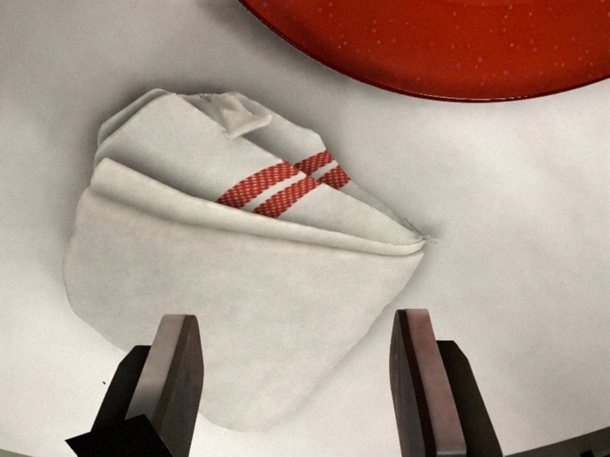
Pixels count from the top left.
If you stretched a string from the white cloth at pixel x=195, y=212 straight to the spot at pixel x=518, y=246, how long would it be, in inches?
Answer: 6.6 in or so.
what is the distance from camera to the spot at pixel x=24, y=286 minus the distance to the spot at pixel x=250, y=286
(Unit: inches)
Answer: It's 1.9 in deeper.
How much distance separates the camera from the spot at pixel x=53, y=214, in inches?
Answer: 10.9 in.
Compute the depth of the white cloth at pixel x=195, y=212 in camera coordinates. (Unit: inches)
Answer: Depth: 9.0 in.
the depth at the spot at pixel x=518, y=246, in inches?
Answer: About 11.1 in.
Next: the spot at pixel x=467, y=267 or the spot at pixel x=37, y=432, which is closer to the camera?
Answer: The spot at pixel x=467, y=267 is nearer.
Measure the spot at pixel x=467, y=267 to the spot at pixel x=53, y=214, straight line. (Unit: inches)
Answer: ~8.6 in
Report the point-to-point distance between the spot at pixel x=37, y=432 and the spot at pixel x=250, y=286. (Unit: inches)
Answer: Approximately 8.8 in.
